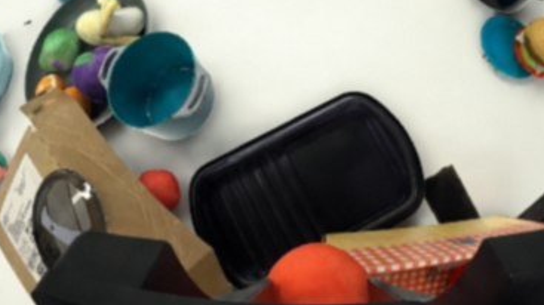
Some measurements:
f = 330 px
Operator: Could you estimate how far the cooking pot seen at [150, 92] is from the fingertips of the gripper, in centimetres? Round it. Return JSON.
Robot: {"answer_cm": 36}
